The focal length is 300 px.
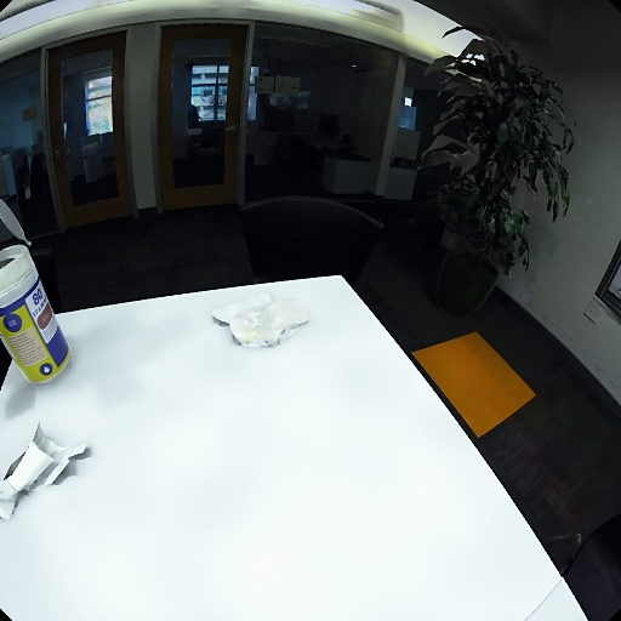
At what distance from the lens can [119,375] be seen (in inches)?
15.78

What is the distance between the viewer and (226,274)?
2.013 meters

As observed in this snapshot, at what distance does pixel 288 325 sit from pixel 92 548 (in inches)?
18.13

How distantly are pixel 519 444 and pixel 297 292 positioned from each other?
4.448 ft

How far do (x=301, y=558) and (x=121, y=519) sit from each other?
0.211 metres

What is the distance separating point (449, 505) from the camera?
0.964 feet

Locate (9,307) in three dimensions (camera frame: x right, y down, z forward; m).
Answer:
(-0.416, -0.004, 0.258)

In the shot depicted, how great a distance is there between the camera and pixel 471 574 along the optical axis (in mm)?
214

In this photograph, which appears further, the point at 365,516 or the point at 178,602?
the point at 365,516

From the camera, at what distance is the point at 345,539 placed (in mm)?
262

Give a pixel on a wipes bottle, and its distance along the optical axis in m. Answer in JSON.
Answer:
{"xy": [46, 363], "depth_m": 0.336}

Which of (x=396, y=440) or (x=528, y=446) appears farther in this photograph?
(x=528, y=446)

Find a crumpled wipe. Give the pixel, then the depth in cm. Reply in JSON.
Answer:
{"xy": [251, 319], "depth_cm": 51.0}

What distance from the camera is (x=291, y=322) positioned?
534mm

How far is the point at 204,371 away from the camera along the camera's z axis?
43.6cm

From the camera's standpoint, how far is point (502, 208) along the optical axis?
1327mm

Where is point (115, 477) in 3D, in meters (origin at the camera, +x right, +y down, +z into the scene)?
(-0.244, 0.209, 0.274)

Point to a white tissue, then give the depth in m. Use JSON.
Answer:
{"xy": [30, 471], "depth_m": 0.216}

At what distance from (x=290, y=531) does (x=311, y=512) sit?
3.4cm

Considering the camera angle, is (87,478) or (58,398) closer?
(87,478)
